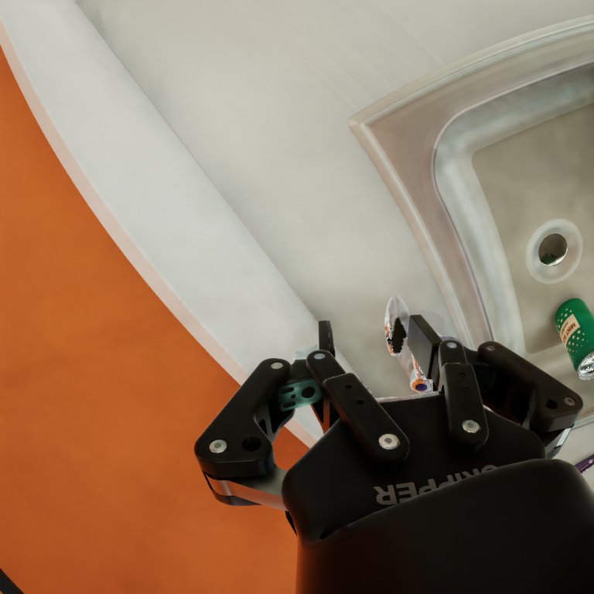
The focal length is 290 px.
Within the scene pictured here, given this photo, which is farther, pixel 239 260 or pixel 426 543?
pixel 239 260

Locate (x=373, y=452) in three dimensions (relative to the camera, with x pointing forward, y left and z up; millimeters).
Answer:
(66, -20, -40)

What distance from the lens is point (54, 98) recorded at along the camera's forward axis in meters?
0.12

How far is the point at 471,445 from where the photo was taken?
62mm

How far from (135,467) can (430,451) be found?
0.15 m

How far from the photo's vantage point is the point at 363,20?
0.412ft

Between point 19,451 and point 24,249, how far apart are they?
109 mm

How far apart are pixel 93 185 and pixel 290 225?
0.15 m

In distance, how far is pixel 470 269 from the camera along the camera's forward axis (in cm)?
20.6

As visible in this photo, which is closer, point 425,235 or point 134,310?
point 134,310

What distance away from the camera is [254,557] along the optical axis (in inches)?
6.06

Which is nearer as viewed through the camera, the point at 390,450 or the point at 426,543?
the point at 426,543

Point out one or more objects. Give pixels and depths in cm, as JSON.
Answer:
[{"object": "faucet handle", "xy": [399, 315], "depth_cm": 15.0}]

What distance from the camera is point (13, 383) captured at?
9.2cm

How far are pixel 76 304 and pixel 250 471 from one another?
0.450ft

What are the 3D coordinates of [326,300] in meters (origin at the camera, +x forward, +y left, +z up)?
(0.271, -0.028, -0.003)

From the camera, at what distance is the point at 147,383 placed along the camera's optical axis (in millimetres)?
155

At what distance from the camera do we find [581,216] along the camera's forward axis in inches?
8.57
